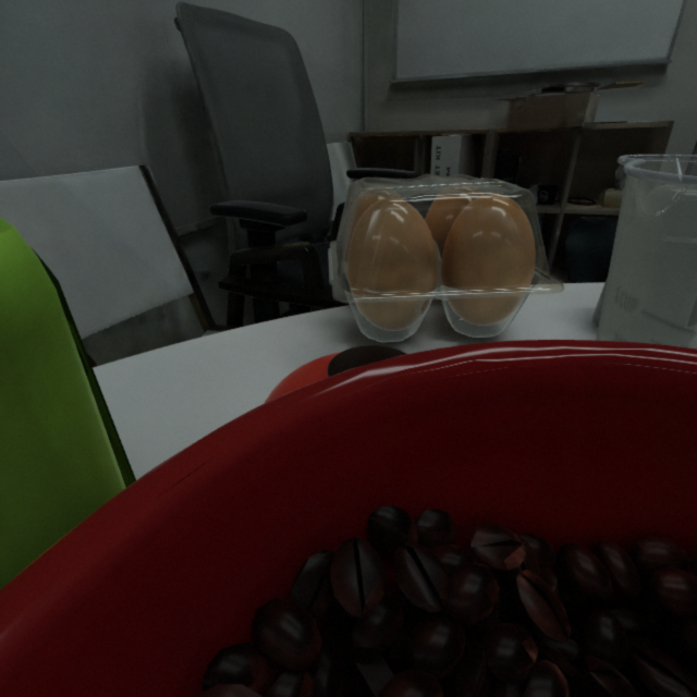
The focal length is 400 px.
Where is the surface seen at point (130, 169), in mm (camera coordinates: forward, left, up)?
(880, 481, 394)

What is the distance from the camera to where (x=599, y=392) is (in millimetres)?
80

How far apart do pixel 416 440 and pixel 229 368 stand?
0.426 feet

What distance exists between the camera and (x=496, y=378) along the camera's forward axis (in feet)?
0.263

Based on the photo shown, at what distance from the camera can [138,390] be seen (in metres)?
0.173

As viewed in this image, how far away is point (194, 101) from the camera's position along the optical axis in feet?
3.648

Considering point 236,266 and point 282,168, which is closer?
point 236,266

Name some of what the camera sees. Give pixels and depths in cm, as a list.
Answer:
- egg carton (485, 263): 17.4 cm
- office chair (288, 179): 119.5 cm

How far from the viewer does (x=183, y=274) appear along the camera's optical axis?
97.1 centimetres

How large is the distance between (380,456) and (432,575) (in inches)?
0.81

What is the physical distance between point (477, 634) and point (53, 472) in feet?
0.250

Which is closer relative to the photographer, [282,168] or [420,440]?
[420,440]

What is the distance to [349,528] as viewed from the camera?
2.80 inches

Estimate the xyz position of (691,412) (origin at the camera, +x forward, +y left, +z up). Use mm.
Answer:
(76, -65, -12)

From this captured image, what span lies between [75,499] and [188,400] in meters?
0.102

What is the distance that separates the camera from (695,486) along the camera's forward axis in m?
0.077

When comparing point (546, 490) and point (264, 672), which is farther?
point (546, 490)

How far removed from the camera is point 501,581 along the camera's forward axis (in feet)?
0.253
